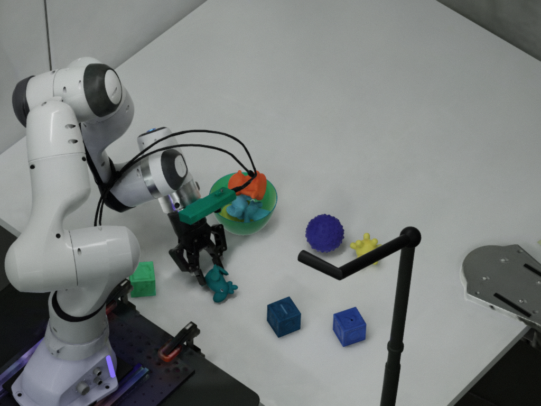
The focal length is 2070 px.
3D distance between the teal toy seen at column 221, row 295 and the purple ball seen at column 319, row 236 (m) = 0.25
distance between the spot at column 472, row 114 and the dark blue cube seen at column 287, row 310 (m) = 0.78
camera-to-purple ball seen at column 319, row 236 distance (m) = 4.52
the teal toy seen at column 221, row 295 depth value (m) = 4.47
